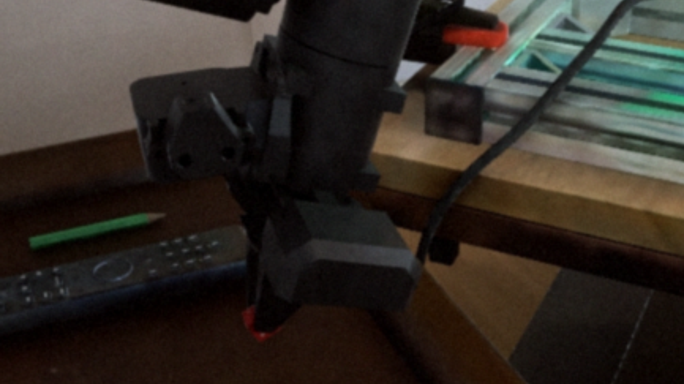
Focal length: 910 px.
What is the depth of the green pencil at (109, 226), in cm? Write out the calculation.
Real size ≈ 8.8 cm
Endpoints: (30, 244), (165, 214)
Apparent size = √((165 − 30)² + (244 − 214)²) = 138 px
Depth = focal length × real size ÷ apparent size = 910 × 8.8 ÷ 138 = 58.0 cm
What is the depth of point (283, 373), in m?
0.498
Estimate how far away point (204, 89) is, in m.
0.405
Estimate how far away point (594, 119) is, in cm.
52.9
